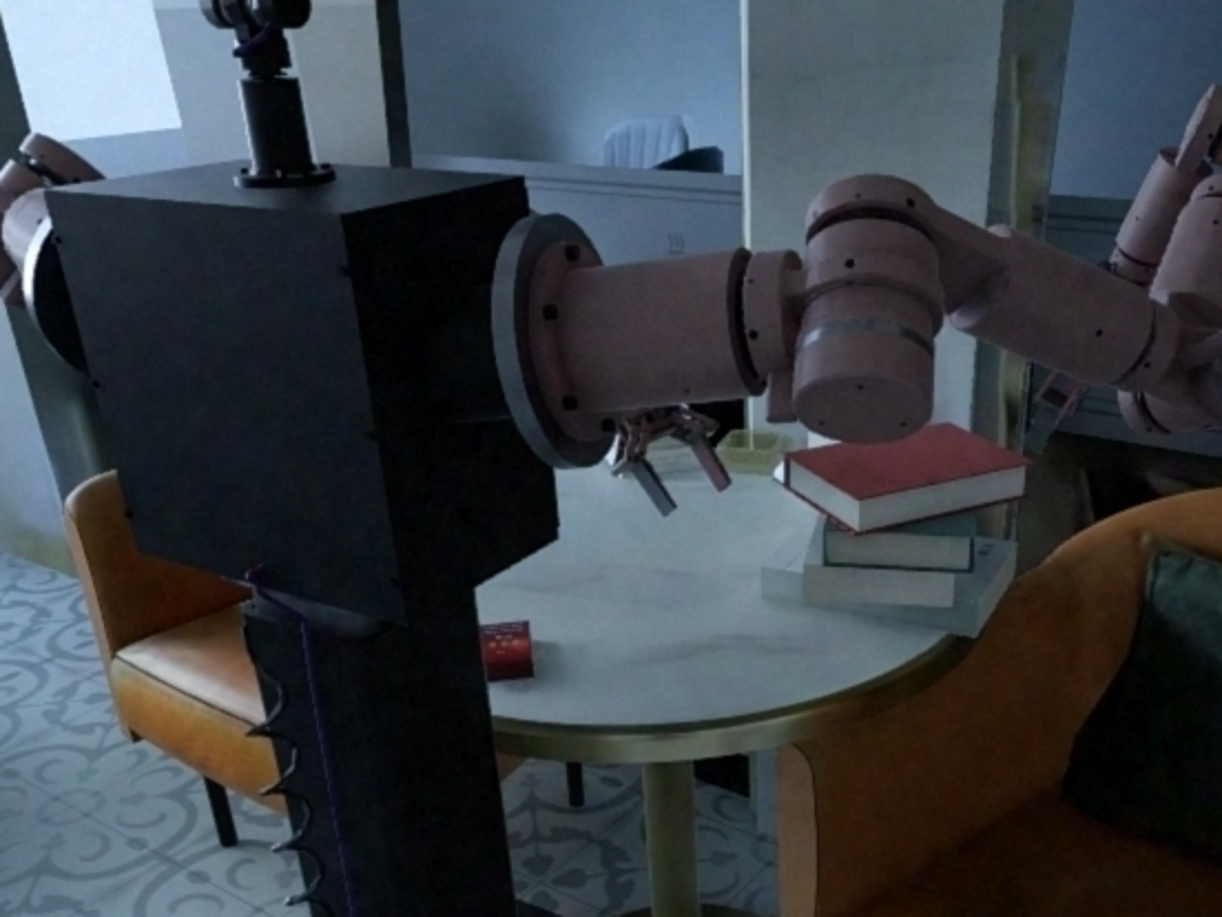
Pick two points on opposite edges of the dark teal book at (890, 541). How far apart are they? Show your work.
True size ≈ 15.0 cm
Opposite edges: (823, 541), (973, 541)
Size in pixels = 973 − 823 = 150 px
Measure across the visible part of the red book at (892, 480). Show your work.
True size ≈ 23.8 cm
Opposite edges: (801, 498), (1023, 456)
Size in pixels = √((1023 − 801)² + (498 − 456)²) = 226 px
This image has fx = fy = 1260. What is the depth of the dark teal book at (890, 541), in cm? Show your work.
Depth = focal length × true size / size in pixels = 1260 × 15.0 / 150 = 126.0 cm
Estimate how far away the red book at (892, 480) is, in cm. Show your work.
Depth = focal length × true size / size in pixels = 1260 × 23.8 / 226 = 132.7 cm
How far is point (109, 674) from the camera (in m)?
2.08
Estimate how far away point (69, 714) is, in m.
2.65
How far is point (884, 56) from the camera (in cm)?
154.7
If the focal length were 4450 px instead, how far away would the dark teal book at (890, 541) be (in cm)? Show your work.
Depth = focal length × true size / size in pixels = 4450 × 15.0 / 150 = 445.0 cm
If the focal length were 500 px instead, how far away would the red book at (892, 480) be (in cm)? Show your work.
Depth = focal length × true size / size in pixels = 500 × 23.8 / 226 = 52.7 cm
